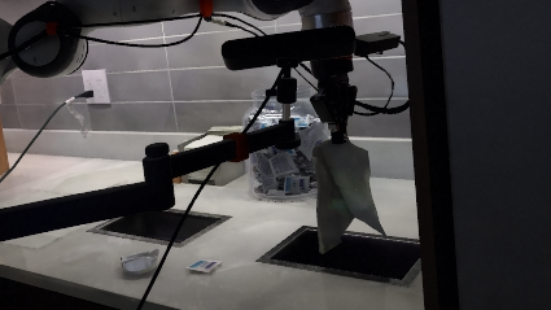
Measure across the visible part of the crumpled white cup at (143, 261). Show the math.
Real size: about 7.1 cm
Endpoints: (122, 266), (159, 258)
Size in the image = sqrt((159 - 122)^2 + (266 - 258)^2) = 38 px
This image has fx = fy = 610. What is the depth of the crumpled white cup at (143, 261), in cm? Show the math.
Distance from the camera = focal length * real size / size in the image = 610 * 7.1 / 38 = 114.0 cm
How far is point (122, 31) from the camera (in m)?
1.998
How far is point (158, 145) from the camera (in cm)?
62.6
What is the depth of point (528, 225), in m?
0.669
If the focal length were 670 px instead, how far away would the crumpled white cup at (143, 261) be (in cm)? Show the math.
Distance from the camera = focal length * real size / size in the image = 670 * 7.1 / 38 = 125.2 cm
